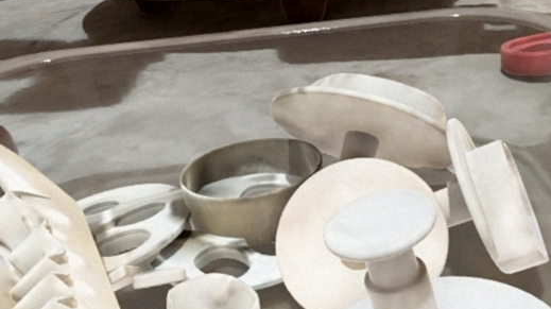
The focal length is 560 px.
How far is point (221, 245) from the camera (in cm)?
14.9
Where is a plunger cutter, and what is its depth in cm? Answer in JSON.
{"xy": [492, 177], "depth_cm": 12.5}
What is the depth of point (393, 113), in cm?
13.7
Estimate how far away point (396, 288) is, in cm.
8.7
